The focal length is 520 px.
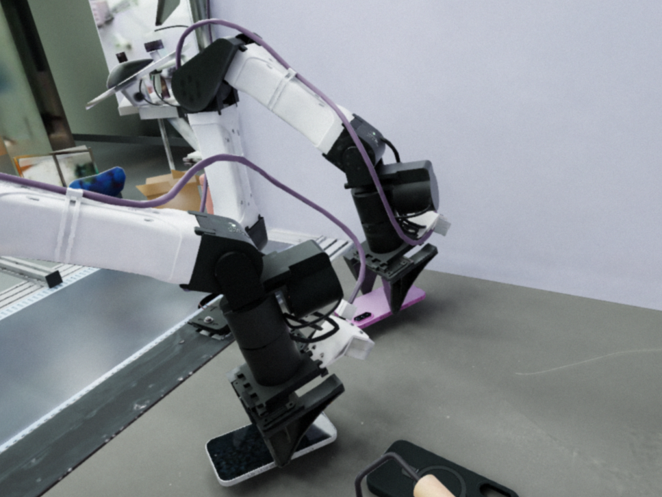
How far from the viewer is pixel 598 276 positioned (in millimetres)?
894

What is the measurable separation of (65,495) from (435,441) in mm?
440

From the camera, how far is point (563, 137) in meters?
0.832

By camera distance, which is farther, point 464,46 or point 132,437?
point 464,46

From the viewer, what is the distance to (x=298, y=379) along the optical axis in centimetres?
56.4

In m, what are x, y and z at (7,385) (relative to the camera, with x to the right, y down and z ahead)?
(-0.509, 0.215, 0.825)

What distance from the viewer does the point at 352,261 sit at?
2.783 feet

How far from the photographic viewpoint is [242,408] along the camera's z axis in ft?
2.340

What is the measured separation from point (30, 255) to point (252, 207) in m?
0.457

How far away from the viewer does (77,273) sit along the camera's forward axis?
1.182 metres

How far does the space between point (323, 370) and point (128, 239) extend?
0.252 metres

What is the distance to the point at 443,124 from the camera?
3.064ft

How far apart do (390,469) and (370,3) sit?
2.474 ft

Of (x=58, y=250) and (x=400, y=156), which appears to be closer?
(x=58, y=250)

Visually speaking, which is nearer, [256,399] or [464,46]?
[256,399]

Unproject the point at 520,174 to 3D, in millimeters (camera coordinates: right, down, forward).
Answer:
(325, -127, 894)

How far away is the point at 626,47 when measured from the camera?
0.737 m
